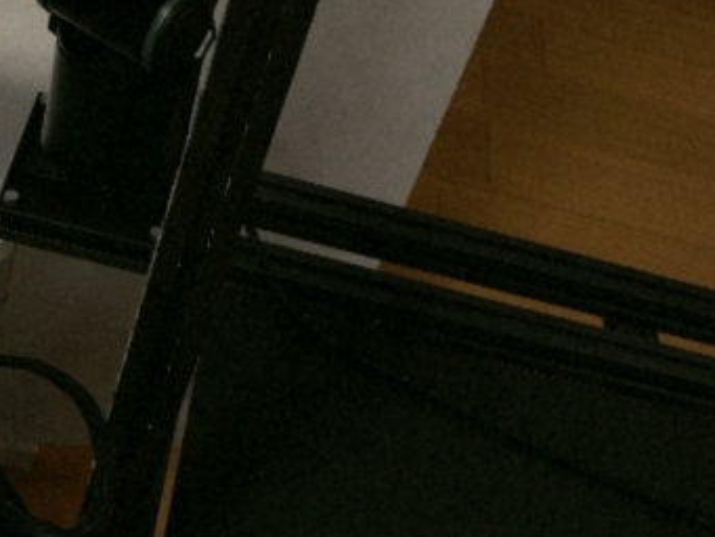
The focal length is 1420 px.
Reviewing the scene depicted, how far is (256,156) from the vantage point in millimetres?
549

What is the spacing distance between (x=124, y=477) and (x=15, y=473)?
1.089 meters

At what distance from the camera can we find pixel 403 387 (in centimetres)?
94.3

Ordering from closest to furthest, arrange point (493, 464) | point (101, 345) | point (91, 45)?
point (91, 45)
point (493, 464)
point (101, 345)

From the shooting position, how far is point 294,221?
1019 millimetres

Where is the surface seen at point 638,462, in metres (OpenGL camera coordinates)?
(0.189, -0.130, -0.961)

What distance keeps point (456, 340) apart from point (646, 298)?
6.29 inches

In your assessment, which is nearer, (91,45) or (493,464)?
(91,45)

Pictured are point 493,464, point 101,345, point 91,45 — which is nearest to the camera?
point 91,45

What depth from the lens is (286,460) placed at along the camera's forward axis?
0.877 meters

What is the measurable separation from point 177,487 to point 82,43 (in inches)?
10.74

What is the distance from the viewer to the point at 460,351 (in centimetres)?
99.0

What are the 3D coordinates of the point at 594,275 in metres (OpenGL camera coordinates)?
(0.175, -0.005, -1.045)

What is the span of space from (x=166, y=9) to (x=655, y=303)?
43.4cm

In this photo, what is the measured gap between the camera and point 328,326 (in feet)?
3.166

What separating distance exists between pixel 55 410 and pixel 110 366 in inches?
3.79

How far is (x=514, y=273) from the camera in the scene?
40.75 inches

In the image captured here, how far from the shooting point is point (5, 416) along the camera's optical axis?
168.7cm

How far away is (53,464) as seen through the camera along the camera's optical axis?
5.777 feet

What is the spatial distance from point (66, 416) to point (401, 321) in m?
0.830

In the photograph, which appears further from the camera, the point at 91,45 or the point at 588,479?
the point at 588,479

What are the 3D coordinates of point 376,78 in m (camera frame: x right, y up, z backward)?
(0.019, 0.189, -1.411)
